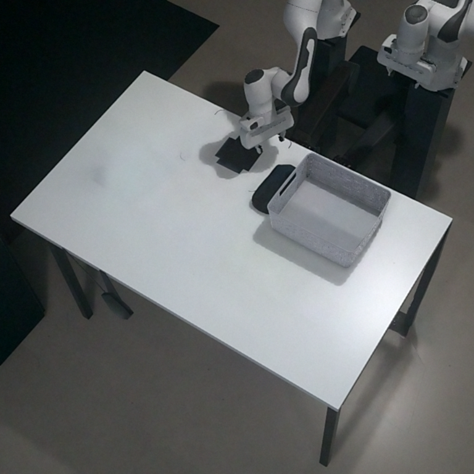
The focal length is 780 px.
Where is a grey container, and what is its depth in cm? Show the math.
Pixel: (351, 222)
Endpoints: (305, 248), (346, 169)
Span in pixels = sqrt((346 - 305)**2 + (248 - 169)**2) = 89 px
Physical span ~ 30.8 cm
Depth = focal length * physical span / span in pixels = 780 * 30.8 / 89 = 269.9 cm
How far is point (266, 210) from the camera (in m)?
2.73
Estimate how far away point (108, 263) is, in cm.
267.3
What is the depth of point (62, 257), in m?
2.95
